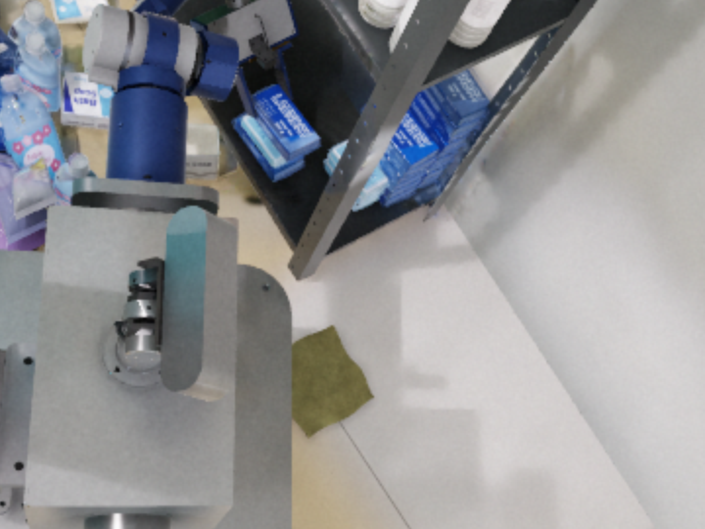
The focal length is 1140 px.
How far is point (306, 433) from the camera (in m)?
1.879
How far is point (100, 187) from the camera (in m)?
1.108
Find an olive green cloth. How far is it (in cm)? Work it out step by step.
Position in the image: (328, 375)
Edge pixels: (298, 339), (341, 421)
Size in the image = √((341 − 298)² + (421 − 339)²) = 93 px
Real size ≈ 15.7 cm
Distance = focal length × real size ÷ size in the image = 1140 × 15.7 ÷ 93 = 192.5 cm
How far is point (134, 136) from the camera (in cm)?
117.2
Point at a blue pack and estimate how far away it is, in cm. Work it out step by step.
Position in the image: (277, 110)
Edge pixels: (258, 90), (306, 154)
Size in the image = √((306 − 258)² + (154 − 90)²) = 80 px
Real size ≈ 13.2 cm
Distance = focal length × real size ÷ size in the image = 1140 × 13.2 ÷ 80 = 188.1 cm
